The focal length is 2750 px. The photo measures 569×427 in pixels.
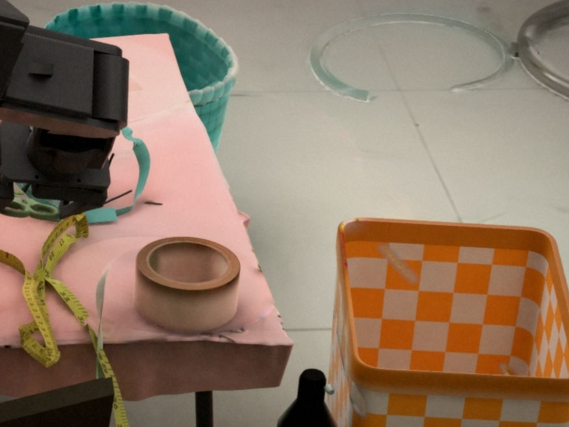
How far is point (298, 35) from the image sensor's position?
392.5 centimetres

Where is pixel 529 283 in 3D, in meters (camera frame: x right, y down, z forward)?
(0.265, 0.076, 2.965)

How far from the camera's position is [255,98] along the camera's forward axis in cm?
373.9

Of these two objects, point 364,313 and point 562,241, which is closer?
point 364,313

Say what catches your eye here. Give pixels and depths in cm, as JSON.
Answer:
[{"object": "brown tape roll", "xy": [190, 272], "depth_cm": 270.4}, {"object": "yellow measuring tape", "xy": [52, 355], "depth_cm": 256.7}, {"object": "green handled scissors", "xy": [30, 211], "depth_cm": 261.2}, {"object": "black bottle", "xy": [314, 425], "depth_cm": 266.7}, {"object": "turquoise strip", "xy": [143, 152], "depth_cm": 285.5}]

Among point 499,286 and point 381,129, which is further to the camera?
point 381,129

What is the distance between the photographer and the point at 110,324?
263.4 centimetres

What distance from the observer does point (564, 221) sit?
138.40 inches

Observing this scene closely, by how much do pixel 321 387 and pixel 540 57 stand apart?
4.507ft

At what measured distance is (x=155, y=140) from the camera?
2.97 metres

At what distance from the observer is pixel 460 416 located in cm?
270.0

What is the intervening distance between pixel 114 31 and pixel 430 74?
62.6 centimetres

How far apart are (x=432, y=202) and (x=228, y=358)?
93.6cm

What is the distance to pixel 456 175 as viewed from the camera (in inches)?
141.64

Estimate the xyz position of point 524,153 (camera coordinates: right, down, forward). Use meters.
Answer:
(0.321, -0.080, 3.669)

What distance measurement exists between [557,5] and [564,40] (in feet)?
0.23

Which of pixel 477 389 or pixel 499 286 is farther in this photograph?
pixel 499 286

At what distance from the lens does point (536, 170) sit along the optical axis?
363.0cm
